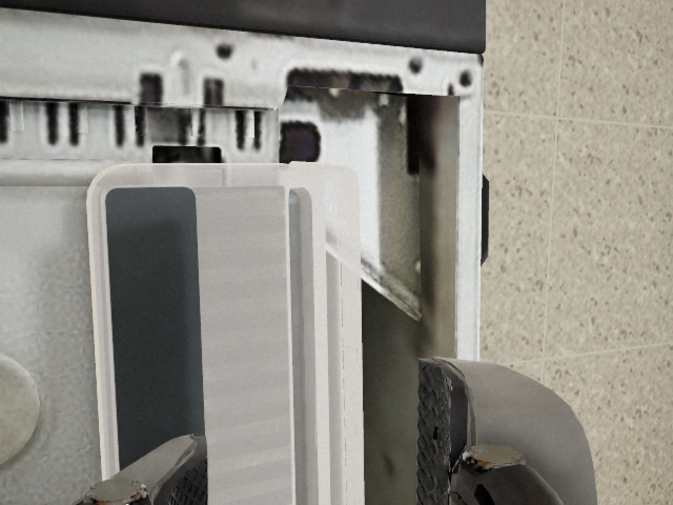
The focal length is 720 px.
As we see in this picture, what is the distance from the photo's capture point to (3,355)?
17.8cm

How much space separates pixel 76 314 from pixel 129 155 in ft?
0.14

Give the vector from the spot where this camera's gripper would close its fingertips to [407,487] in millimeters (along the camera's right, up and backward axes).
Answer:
(32, -48, -133)

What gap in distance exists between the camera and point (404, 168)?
25.3 centimetres

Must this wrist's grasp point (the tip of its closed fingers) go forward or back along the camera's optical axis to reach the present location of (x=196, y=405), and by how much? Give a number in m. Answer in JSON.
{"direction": "forward", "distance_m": 0.041}

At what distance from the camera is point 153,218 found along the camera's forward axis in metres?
0.18

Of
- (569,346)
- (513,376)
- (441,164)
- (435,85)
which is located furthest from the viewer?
(569,346)

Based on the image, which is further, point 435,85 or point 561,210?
point 561,210

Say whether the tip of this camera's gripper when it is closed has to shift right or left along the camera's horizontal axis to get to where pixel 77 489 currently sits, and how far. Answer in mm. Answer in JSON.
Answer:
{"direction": "left", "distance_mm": 63}

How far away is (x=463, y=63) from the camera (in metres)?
0.23

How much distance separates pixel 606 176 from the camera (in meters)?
1.56

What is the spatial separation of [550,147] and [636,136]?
258 mm

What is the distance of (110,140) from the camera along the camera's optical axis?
0.607ft

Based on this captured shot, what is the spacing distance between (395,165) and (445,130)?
21mm

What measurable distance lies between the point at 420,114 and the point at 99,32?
0.12 m

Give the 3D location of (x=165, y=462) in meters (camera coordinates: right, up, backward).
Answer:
(-0.029, -0.036, -0.125)

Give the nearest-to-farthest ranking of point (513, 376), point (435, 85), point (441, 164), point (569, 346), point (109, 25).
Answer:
point (513, 376) < point (109, 25) < point (435, 85) < point (441, 164) < point (569, 346)

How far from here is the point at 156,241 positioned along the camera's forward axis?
180mm

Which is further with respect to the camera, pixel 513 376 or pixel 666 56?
pixel 666 56

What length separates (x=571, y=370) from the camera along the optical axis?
61.99 inches

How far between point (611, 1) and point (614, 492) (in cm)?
110.3

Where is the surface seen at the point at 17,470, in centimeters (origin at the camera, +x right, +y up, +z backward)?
(-8.0, -5.5, -18.1)

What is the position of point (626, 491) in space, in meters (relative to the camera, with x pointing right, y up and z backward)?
(0.684, -0.565, -1.705)

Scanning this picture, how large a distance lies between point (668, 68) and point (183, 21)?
1.67 m

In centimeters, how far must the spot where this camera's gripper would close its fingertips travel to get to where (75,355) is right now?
7.5

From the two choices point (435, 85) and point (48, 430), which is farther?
point (435, 85)

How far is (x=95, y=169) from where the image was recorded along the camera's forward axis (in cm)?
18.2
